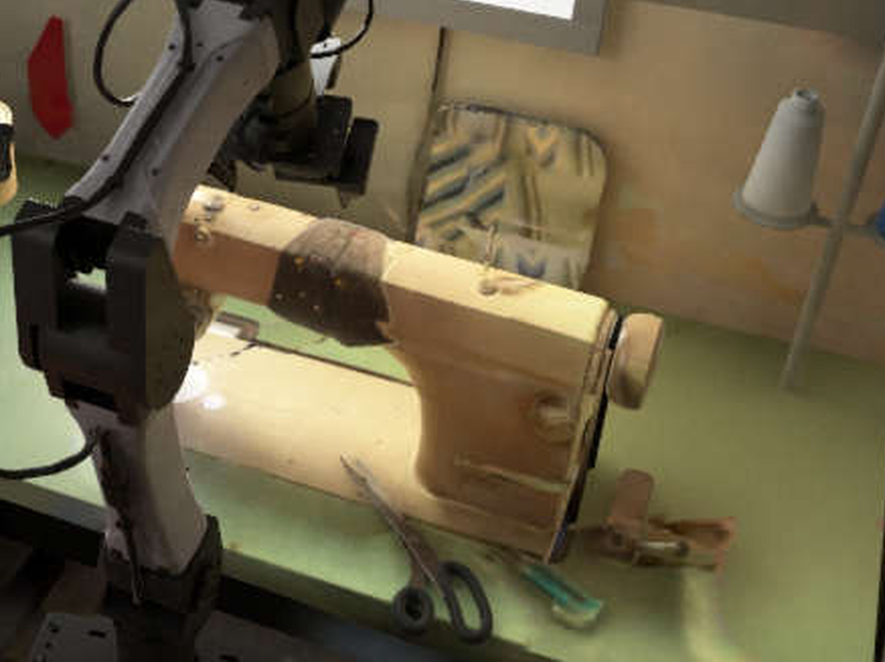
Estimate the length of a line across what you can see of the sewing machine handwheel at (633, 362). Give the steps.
Physical size ≈ 8.2 cm
Edge pixels: (622, 408), (647, 313)
Apparent size = √((647 - 622)² + (408 - 313)²) = 98 px
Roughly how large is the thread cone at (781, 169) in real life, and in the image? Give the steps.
Physical size ≈ 12.2 cm
Edge pixels: (773, 220), (795, 91)
Apparent size = √((795 - 773)² + (220 - 91)²) = 131 px
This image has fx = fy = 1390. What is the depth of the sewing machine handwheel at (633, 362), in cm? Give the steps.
Distance = focal length × physical size / apparent size = 1390 × 8.2 / 98 = 116.3 cm
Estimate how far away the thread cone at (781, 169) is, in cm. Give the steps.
Distance = focal length × physical size / apparent size = 1390 × 12.2 / 131 = 129.5 cm
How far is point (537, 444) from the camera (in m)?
1.21
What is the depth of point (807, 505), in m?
1.28
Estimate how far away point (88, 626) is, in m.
1.14
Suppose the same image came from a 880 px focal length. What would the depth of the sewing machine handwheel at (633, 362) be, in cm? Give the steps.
Distance = focal length × physical size / apparent size = 880 × 8.2 / 98 = 73.6 cm
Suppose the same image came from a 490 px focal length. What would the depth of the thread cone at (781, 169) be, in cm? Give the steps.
Distance = focal length × physical size / apparent size = 490 × 12.2 / 131 = 45.6 cm
